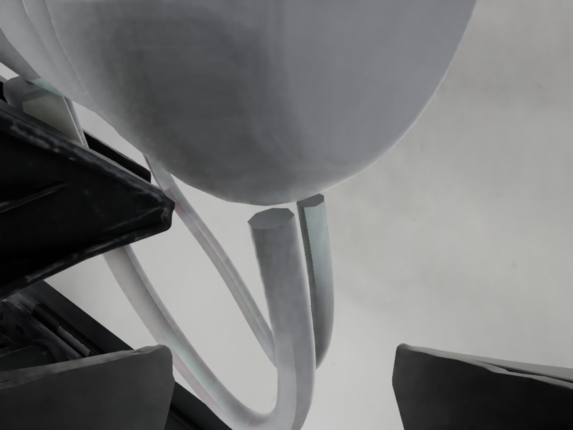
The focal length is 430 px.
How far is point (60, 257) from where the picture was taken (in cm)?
12.2

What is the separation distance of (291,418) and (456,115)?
0.240 m

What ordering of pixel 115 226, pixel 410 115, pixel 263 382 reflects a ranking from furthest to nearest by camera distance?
pixel 263 382
pixel 115 226
pixel 410 115

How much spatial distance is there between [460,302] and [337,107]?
26.4cm

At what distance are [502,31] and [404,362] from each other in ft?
0.863

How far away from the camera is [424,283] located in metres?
0.301

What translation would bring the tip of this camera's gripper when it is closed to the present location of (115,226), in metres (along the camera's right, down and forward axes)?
(-0.052, -0.025, 0.036)

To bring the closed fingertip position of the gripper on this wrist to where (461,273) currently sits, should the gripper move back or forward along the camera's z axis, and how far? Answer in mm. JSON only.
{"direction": "forward", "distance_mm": 194}

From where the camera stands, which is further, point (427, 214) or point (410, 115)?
point (427, 214)

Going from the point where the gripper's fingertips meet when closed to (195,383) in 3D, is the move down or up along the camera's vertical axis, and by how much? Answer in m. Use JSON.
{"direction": "down", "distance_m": 0.036}

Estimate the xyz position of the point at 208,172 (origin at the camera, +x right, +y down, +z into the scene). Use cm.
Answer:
(-1.1, -0.6, 6.3)

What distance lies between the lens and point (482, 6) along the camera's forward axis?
0.921 feet

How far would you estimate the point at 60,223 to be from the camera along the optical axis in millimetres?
123

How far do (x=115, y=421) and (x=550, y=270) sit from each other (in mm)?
278

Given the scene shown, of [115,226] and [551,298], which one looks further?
[551,298]

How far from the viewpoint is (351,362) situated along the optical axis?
32.6 cm

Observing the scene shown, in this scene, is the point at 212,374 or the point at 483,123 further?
the point at 483,123

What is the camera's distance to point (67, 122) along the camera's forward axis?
118 mm

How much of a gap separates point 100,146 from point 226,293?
249 mm

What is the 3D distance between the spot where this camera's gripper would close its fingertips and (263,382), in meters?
0.286

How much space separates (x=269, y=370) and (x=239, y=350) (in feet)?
0.103

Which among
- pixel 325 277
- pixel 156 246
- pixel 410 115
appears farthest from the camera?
pixel 156 246

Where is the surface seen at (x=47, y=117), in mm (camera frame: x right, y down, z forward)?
(-63, -26, 113)

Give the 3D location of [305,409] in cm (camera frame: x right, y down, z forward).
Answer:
(0.5, 5.2, 11.5)

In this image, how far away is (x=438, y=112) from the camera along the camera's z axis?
29.4cm

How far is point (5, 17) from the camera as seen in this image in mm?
76

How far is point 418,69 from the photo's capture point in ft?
0.253
